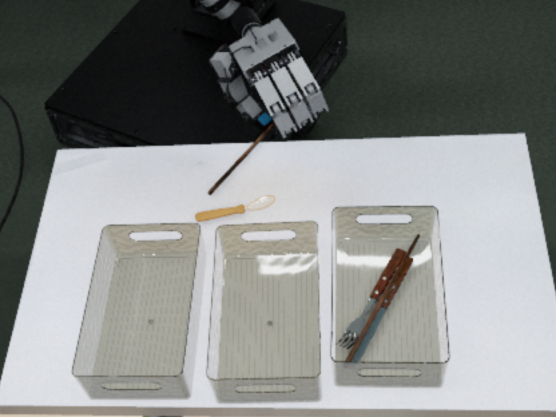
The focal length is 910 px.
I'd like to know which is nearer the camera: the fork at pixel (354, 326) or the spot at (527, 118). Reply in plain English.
The nearer one is the fork at pixel (354, 326).

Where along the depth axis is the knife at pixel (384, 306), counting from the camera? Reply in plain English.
Around 1.33 m.

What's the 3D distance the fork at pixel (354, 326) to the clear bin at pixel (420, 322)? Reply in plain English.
It comes to 0.09 m.

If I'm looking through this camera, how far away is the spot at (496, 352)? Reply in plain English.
Maybe 1.29 m.

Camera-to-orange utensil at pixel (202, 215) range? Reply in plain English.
I'd say 1.47 m.

